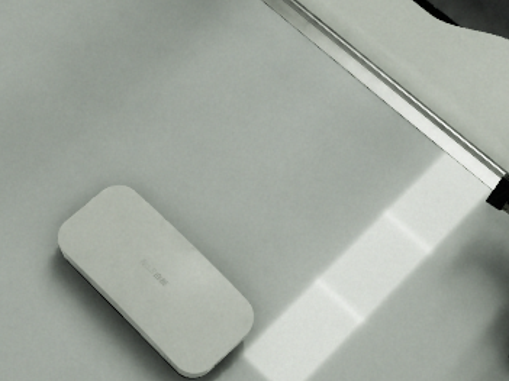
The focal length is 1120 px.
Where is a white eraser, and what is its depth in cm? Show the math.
Pixel: (196, 322)
Edges: (82, 207), (228, 353)
Apparent size = √((228 − 82)² + (353 − 207)²) = 206 px
Actual size ≈ 12.9 cm
Depth = focal length × actual size ÷ apparent size = 1120 × 12.9 ÷ 206 = 70.1 cm
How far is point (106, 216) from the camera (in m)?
0.689
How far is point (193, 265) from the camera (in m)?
0.676
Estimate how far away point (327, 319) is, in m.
0.699
